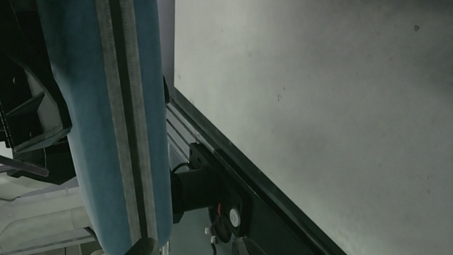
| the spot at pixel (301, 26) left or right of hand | right |
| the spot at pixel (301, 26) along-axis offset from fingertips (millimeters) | 332 |
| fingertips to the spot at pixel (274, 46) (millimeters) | 405 |
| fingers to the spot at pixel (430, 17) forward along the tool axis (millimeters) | 207 |
